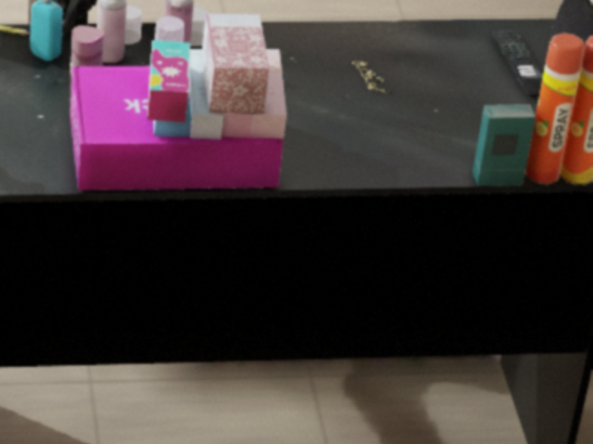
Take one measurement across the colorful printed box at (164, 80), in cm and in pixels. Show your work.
Real size ≈ 6.4 cm
Edge pixels: (150, 80), (188, 82)
Apparent size = √((188 − 150)² + (82 − 80)²) = 38 px
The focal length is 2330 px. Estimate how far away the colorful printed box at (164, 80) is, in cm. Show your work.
Distance = focal length × real size ÷ apparent size = 2330 × 6.4 ÷ 38 = 392.4 cm
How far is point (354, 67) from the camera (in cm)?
431.8
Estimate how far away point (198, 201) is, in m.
4.023
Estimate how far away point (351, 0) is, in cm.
603.7
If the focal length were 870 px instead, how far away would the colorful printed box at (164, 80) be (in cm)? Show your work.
Distance = focal length × real size ÷ apparent size = 870 × 6.4 ÷ 38 = 146.5 cm
